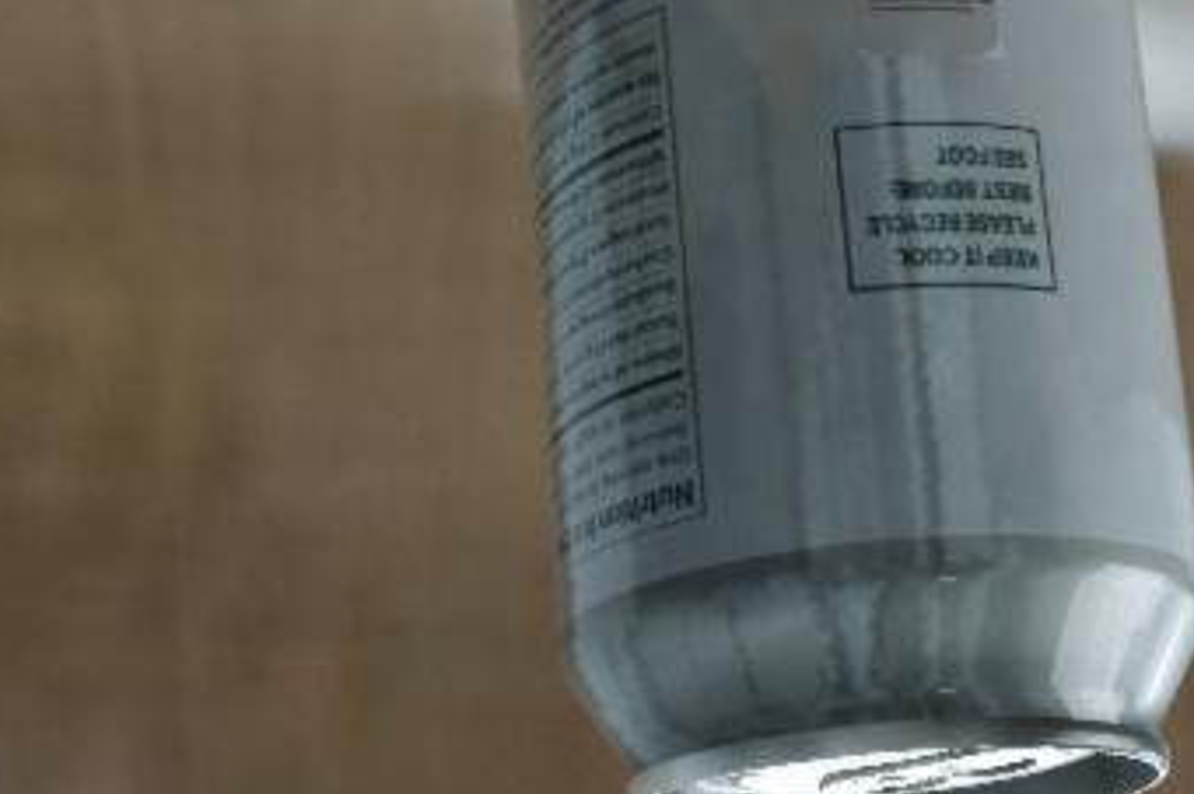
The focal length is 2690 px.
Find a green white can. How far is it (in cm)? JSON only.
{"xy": [901, 550], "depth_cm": 24.6}
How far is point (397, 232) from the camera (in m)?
0.43
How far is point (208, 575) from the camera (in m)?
0.45
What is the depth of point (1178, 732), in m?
0.48
